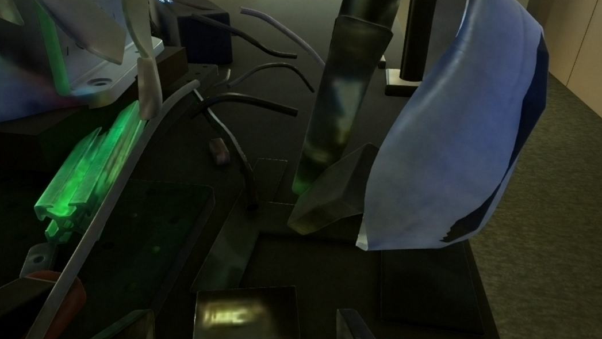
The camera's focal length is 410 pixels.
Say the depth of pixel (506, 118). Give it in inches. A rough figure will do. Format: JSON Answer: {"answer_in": 4}
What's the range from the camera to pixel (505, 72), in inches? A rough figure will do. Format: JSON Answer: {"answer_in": 4}
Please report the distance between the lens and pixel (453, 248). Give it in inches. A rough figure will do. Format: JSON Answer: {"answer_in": 9}
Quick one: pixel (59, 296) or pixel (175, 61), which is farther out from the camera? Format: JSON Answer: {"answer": "pixel (175, 61)"}
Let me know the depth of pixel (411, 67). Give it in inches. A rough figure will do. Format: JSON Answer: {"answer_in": 17}
